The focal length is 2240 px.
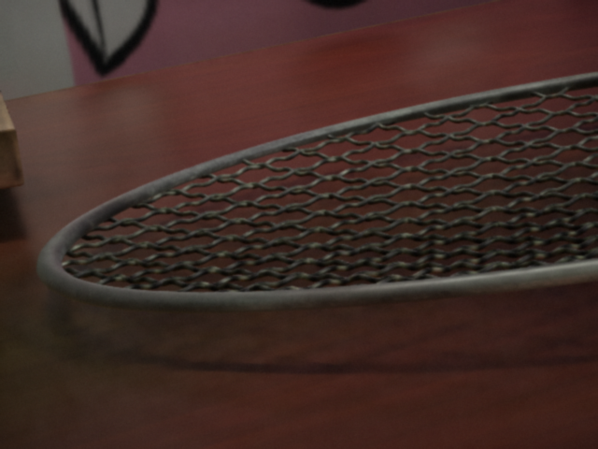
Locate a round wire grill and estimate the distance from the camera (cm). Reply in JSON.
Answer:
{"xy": [581, 270], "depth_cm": 38.0}

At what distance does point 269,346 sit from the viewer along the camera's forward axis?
42.5cm

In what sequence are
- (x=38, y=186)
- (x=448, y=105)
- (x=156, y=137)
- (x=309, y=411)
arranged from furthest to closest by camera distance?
(x=156, y=137) → (x=38, y=186) → (x=448, y=105) → (x=309, y=411)

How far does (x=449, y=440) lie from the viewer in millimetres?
346

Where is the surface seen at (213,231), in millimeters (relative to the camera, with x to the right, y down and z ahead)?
(-20, 2, 527)

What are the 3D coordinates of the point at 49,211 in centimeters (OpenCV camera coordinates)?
(-6.9, -0.4, 62.3)

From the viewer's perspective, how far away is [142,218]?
1.802ft

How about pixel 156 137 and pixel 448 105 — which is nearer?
pixel 448 105

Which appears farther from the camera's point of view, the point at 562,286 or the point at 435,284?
the point at 562,286

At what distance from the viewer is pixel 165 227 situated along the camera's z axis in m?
0.533

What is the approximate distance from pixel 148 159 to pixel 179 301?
0.284 m

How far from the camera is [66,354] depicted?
44.3 cm

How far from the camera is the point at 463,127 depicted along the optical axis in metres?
0.668

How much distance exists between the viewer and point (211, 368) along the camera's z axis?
415 millimetres

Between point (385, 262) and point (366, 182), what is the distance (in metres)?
0.074

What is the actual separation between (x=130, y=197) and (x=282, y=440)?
0.685 ft

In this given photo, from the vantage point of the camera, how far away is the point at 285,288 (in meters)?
0.429

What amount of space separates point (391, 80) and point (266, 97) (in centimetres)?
4.5
